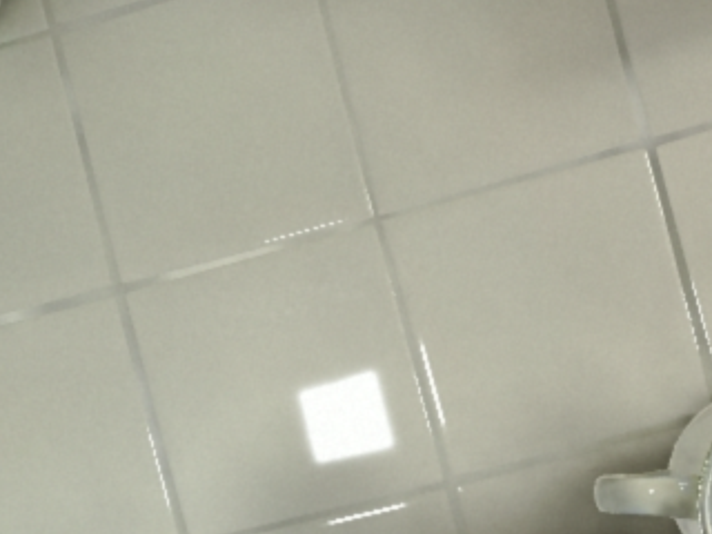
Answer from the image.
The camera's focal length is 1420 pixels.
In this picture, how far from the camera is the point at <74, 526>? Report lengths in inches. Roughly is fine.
23 inches.
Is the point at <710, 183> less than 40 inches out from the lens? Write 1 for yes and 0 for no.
1
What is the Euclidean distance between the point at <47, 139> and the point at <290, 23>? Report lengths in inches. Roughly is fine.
4 inches.
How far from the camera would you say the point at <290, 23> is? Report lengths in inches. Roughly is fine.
23 inches.
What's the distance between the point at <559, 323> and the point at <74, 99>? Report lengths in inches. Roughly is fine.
9 inches.
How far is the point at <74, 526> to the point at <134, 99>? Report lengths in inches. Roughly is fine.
7 inches.
